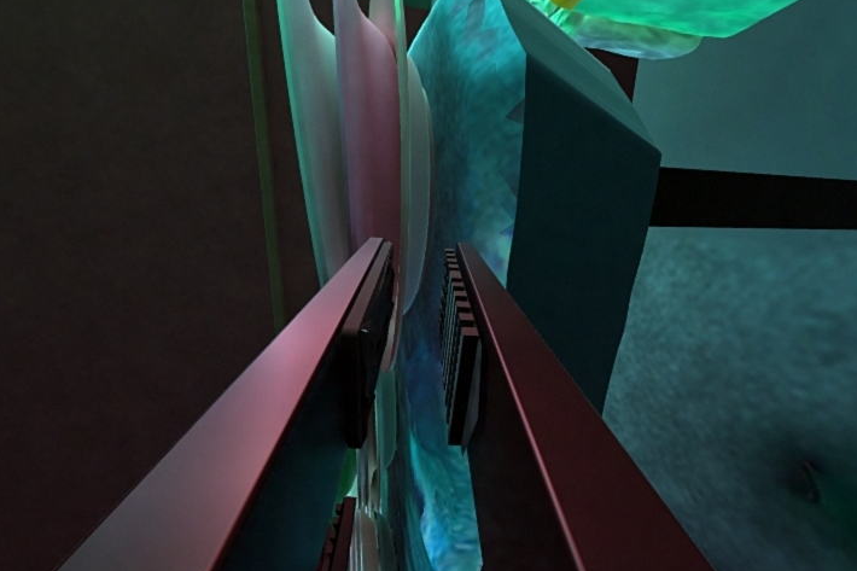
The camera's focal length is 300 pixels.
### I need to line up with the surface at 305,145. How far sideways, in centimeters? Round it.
3 centimeters left

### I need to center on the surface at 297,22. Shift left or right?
left

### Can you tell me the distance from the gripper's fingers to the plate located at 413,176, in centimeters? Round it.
approx. 6 centimeters

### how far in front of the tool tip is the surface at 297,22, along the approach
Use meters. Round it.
approx. 0.02 meters

